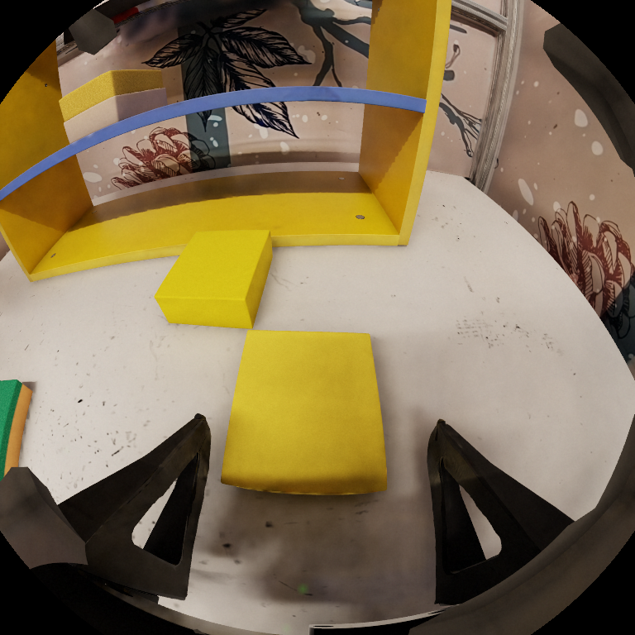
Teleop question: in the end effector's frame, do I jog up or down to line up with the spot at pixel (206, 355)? down
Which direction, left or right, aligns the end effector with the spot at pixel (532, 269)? right
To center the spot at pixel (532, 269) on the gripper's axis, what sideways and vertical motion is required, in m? 0.263 m right and 0.024 m up
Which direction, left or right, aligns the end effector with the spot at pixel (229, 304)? left
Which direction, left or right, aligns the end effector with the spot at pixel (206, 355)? left
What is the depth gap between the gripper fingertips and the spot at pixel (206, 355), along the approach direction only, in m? approximately 0.068 m
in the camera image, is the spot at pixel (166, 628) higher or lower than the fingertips lower
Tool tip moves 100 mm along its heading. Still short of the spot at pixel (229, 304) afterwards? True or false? false
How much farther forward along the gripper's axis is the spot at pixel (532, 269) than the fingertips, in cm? approximately 19.1 cm
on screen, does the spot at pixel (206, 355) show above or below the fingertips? above
